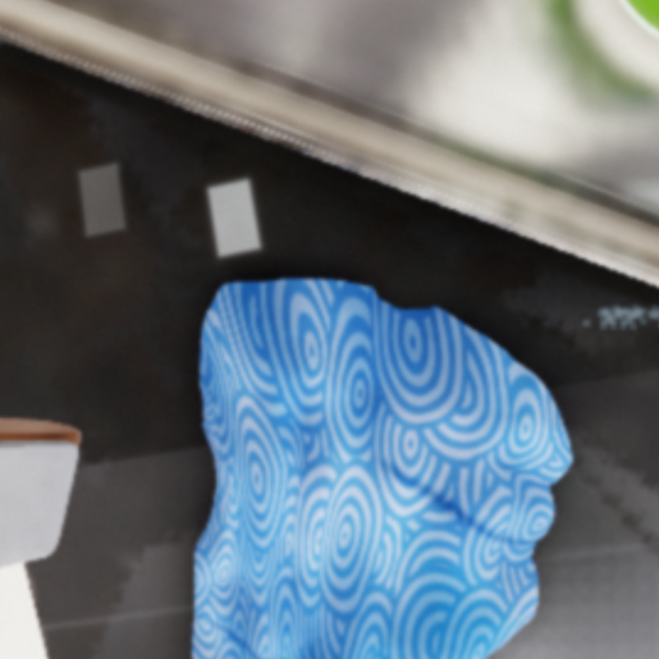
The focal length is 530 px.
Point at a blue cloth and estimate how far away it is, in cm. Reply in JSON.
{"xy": [360, 421], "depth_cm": 16.5}
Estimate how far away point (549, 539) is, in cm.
18.3
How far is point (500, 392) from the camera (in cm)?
16.0
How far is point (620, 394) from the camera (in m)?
0.176
